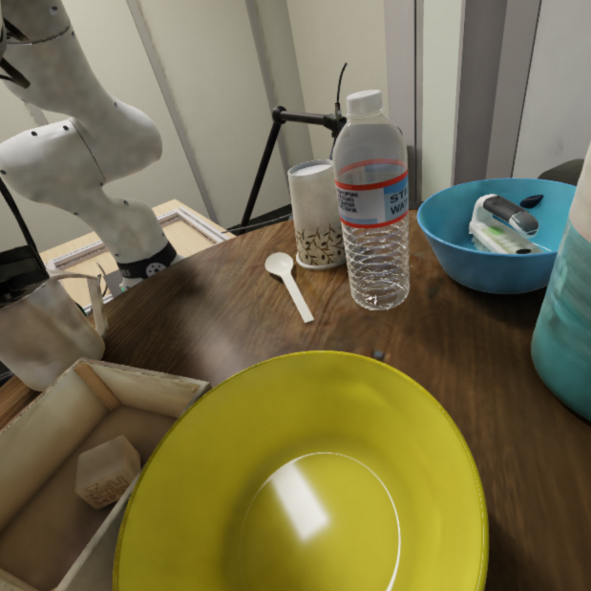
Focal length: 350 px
Q1. Please estimate how far the clear water bottle located at x=382, y=212 lies from the scrub brush located at x=489, y=227. No need to be exact. Reply in plain English.
A1. Taking depth into account, the clear water bottle located at x=382, y=212 and the scrub brush located at x=489, y=227 are 17 centimeters apart.

Q2. Guess how far the scrub brush located at x=489, y=227 is from the lens. No need to be exact. Reply in plain English.
A2. The scrub brush located at x=489, y=227 sits 38 centimeters from the camera.

Q3. Find the depth of the clear water bottle located at x=382, y=212. No need to be exact. Reply in plain English.
A3. From the viewpoint of this photo, the clear water bottle located at x=382, y=212 is 29 centimeters away.

Q4. Which is nearest the camera out of the spot at pixel x=80, y=531 and the spot at pixel x=128, y=509? Reply in plain English.
A4. Between the spot at pixel x=80, y=531 and the spot at pixel x=128, y=509, the one that comes first in depth is the spot at pixel x=128, y=509.

Q5. Farther one, the spot at pixel x=118, y=519 or the spot at pixel x=214, y=412? Reply in plain English.
A5. Measured from the camera, the farther of the spot at pixel x=118, y=519 and the spot at pixel x=214, y=412 is the spot at pixel x=214, y=412.

Q6. What's the camera's distance to the wooden block cube located at x=114, y=473? No need to be exact. Reply in plain English.
A6. From the viewpoint of this photo, the wooden block cube located at x=114, y=473 is 24 centimeters away.

Q7. Compare the depth of the spot at pixel x=583, y=478 and the spot at pixel x=58, y=137. Which is farther? Reply in plain English.
A7. In terms of distance to the camera, between the spot at pixel x=583, y=478 and the spot at pixel x=58, y=137 the larger belongs to the spot at pixel x=58, y=137.

Q8. So how far is the wooden block cube located at x=114, y=473 from the spot at pixel x=80, y=531? No need to be exact. Reply in plain English.
A8. The distance of the wooden block cube located at x=114, y=473 from the spot at pixel x=80, y=531 is about 5 centimeters.

